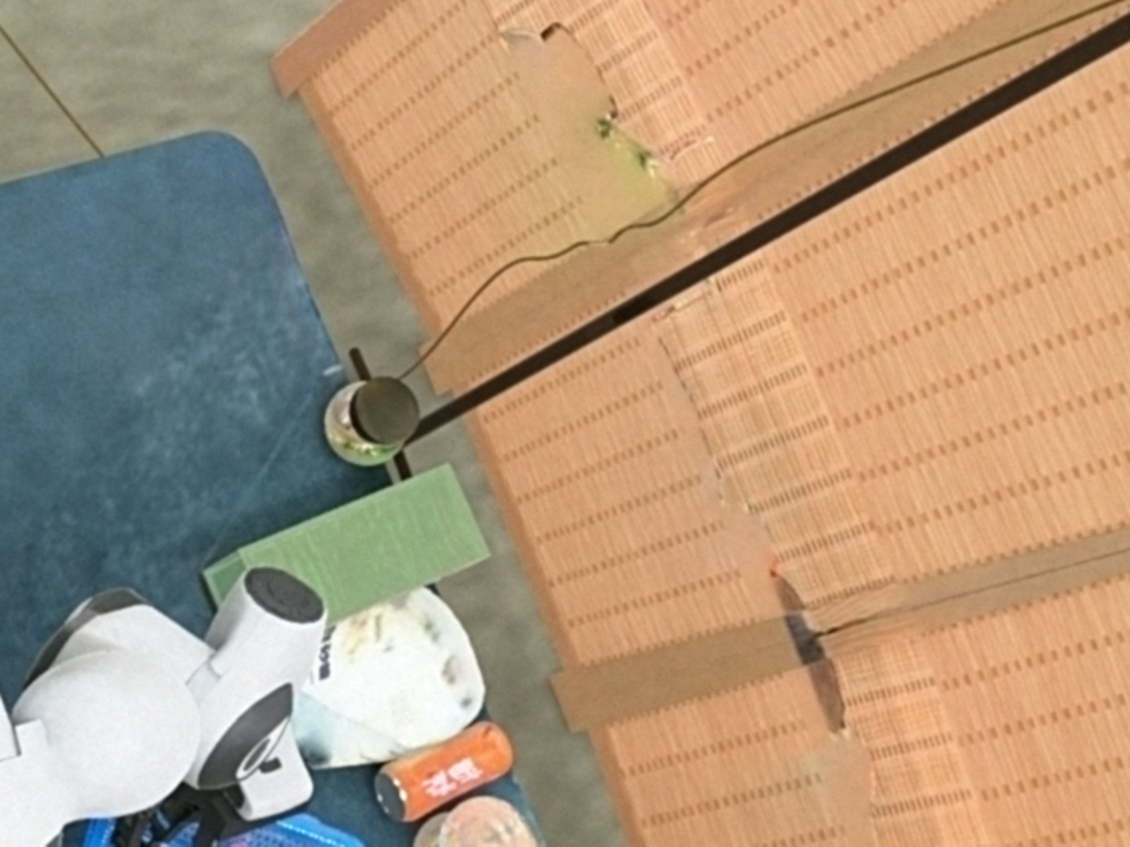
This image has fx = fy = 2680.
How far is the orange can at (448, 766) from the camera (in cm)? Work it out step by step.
Physical size: about 13.2 cm
Edges: (380, 801), (505, 739)
Size in the image = sqrt((505 - 380)^2 + (801 - 739)^2) = 140 px
Distance from the camera = focal length * physical size / size in the image = 2680 * 13.2 / 140 = 252.7 cm
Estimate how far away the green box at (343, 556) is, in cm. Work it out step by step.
Physical size: about 9.8 cm
Edges: (325, 513), (366, 611)
Size in the image = sqrt((366 - 325)^2 + (611 - 513)^2) = 106 px
Distance from the camera = focal length * physical size / size in the image = 2680 * 9.8 / 106 = 247.8 cm
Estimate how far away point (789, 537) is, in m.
2.963
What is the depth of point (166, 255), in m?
2.619
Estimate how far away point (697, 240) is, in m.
2.963
